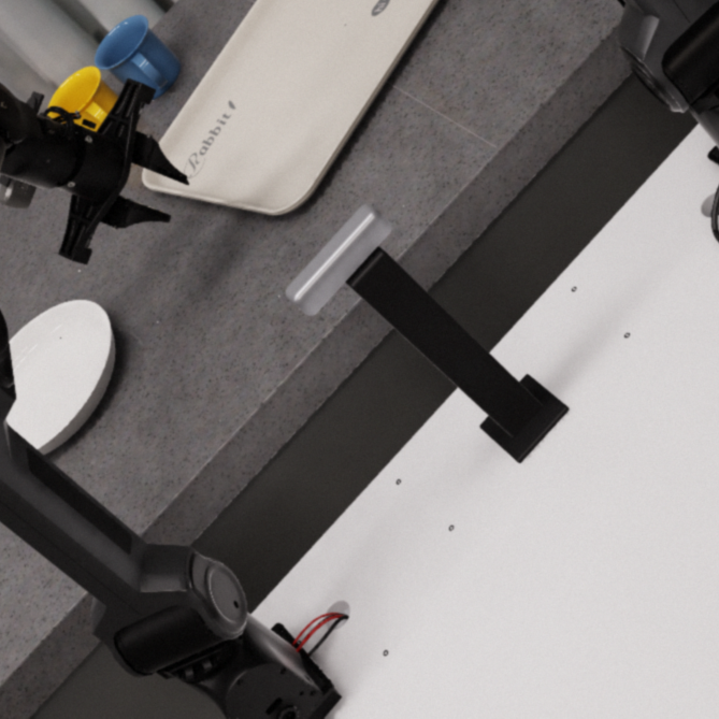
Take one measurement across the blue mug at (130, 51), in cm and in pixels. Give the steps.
Physical span ≈ 9.5 cm
Edge pixels: (110, 31), (168, 89)
Apparent span = sqrt((168 - 110)^2 + (89 - 31)^2) = 82 px
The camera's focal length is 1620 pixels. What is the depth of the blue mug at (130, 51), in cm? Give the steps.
Distance = focal length * physical span / apparent span = 1620 * 9.5 / 82 = 187.7 cm
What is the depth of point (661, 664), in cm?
112.4
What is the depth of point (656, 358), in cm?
127.4
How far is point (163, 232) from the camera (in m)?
1.624
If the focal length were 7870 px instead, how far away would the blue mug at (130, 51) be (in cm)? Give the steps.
Distance = focal length * physical span / apparent span = 7870 * 9.5 / 82 = 911.8 cm
